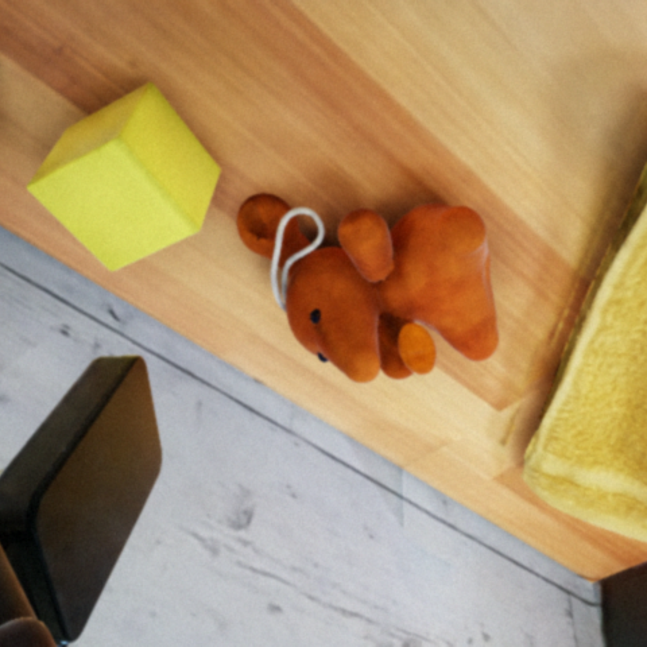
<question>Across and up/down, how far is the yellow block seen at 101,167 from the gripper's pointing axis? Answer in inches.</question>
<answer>left 2.9 in, up 0.8 in</answer>
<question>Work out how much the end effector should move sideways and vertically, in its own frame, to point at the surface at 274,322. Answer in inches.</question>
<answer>left 1.8 in, down 1.7 in</answer>
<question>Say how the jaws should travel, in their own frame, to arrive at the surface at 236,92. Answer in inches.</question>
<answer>left 1.8 in, up 1.3 in, forward 3.2 in</answer>
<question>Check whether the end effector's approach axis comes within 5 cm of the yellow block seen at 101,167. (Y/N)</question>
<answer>N</answer>
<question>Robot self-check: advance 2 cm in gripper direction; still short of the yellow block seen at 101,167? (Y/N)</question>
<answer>Y</answer>
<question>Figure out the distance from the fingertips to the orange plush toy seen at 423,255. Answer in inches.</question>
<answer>2.6 in</answer>
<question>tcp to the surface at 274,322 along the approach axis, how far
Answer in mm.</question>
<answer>106 mm</answer>
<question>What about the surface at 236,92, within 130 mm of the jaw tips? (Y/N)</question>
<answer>Y</answer>
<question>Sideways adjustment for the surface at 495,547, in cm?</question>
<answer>right 3.8 cm</answer>
